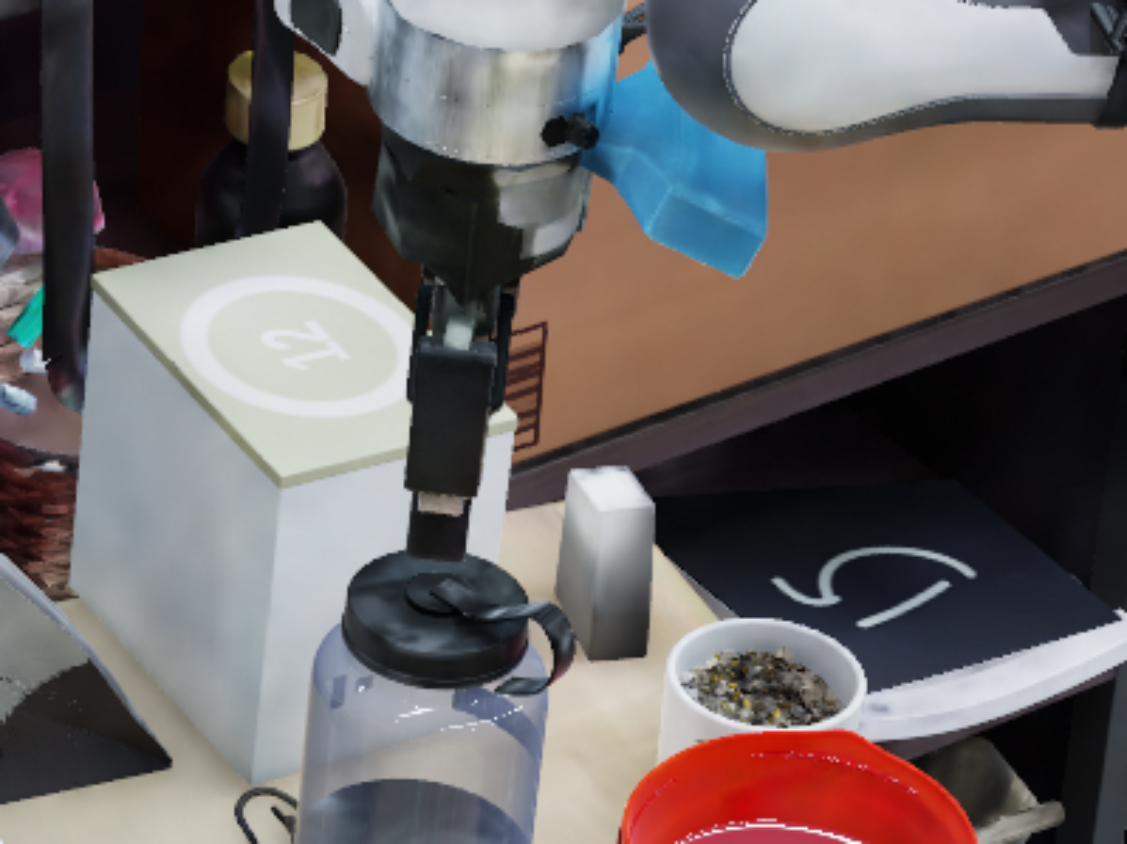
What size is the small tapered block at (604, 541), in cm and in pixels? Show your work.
Real span ≈ 8.2 cm
Edge pixels: (600, 660), (608, 466)
Span in pixels = √((608 − 600)² + (660 − 466)²) = 194 px
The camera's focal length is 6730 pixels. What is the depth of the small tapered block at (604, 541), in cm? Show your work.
Depth = focal length × real span / span in pixels = 6730 × 8.2 / 194 = 284.5 cm
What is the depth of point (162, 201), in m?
3.565
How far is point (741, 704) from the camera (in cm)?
274.4
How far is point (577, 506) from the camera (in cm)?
283.2
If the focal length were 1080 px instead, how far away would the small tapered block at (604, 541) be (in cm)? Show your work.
Depth = focal length × real span / span in pixels = 1080 × 8.2 / 194 = 45.6 cm
